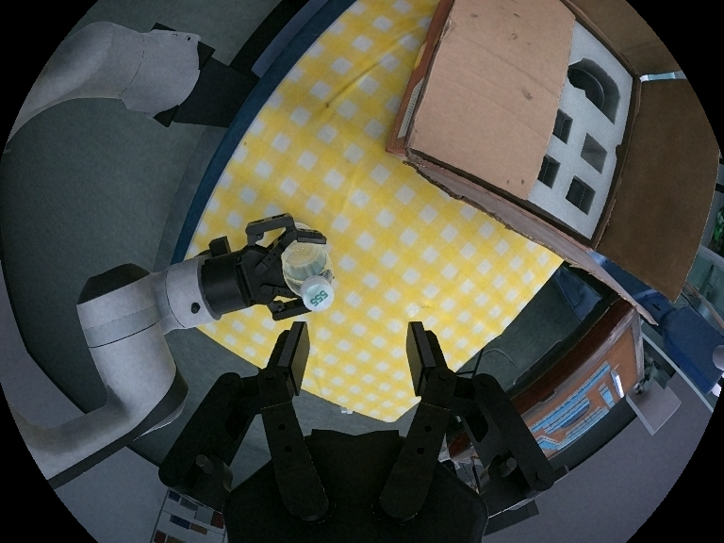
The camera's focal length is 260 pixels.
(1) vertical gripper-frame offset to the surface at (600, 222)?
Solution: Seen from the wrist camera, the surface at (600, 222) sits off the gripper axis vertically, at 4.4cm up.
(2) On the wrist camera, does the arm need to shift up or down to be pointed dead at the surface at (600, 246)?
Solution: In the camera picture, the vertical way to aim at the surface at (600, 246) is up.
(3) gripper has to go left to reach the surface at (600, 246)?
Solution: No.
